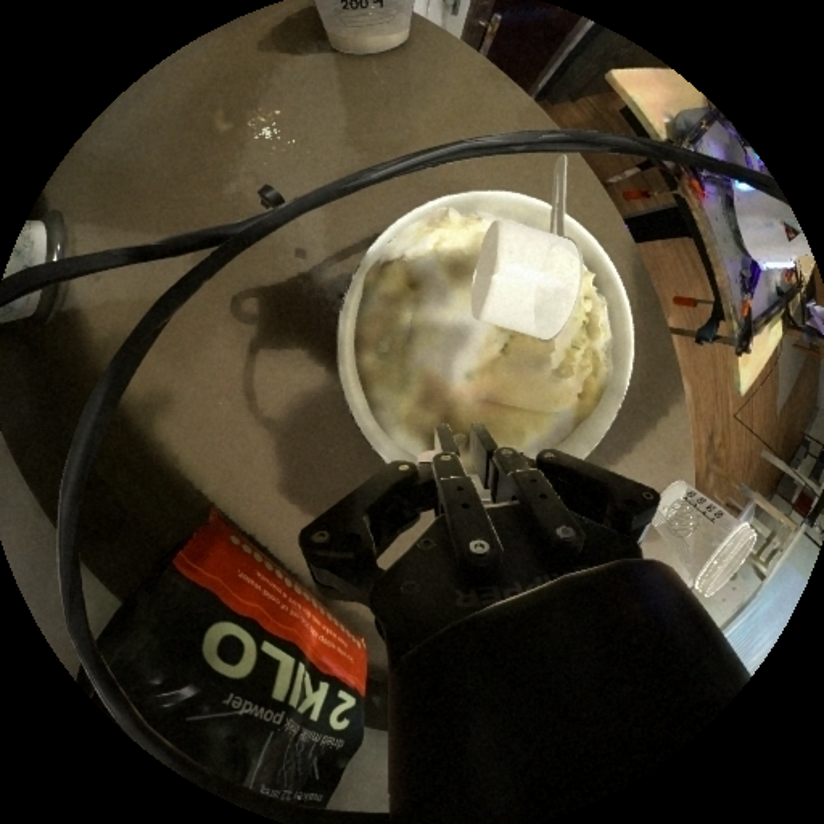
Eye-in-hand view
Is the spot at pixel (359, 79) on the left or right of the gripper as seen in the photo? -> left
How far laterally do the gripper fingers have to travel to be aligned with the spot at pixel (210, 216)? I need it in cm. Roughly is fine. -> 18 centimetres left
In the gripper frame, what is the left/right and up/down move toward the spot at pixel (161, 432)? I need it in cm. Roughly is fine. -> 27 centimetres left, 2 centimetres down
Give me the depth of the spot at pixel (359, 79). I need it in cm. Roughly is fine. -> about 12 centimetres
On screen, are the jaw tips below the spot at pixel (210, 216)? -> yes
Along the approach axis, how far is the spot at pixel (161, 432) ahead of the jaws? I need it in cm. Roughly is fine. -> about 5 centimetres
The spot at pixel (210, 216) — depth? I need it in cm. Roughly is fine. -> about 16 centimetres
